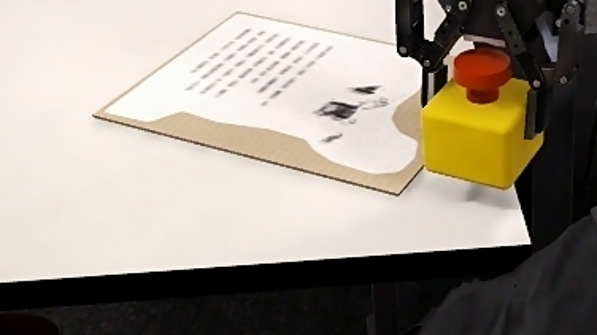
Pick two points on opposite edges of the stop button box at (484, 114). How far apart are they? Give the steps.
Physical span: about 9.5 cm
Edges: (468, 180), (501, 51)
Span in the image = sqrt((501 - 468)^2 + (180 - 51)^2) = 133 px
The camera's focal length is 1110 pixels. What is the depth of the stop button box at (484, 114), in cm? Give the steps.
Depth = focal length * physical span / span in the image = 1110 * 9.5 / 133 = 79.3 cm
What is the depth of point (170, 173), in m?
0.871
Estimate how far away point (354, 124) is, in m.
0.921
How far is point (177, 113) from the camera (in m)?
0.940
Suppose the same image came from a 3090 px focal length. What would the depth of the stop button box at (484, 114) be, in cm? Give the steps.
Depth = focal length * physical span / span in the image = 3090 * 9.5 / 133 = 220.7 cm
